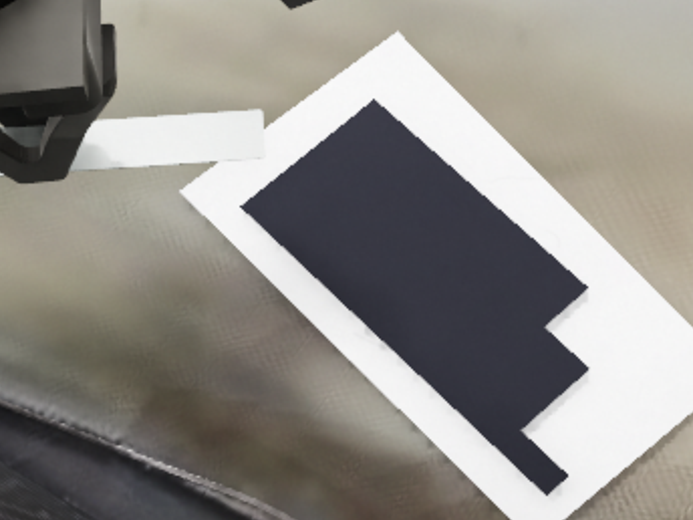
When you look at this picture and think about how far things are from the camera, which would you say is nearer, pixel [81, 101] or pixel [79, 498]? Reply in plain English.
I'd say pixel [81, 101].
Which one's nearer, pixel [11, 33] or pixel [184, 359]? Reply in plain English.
Pixel [11, 33] is closest.
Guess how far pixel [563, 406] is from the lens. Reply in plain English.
Roughly 63.0 centimetres from the viewpoint.
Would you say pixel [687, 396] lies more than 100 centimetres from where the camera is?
no
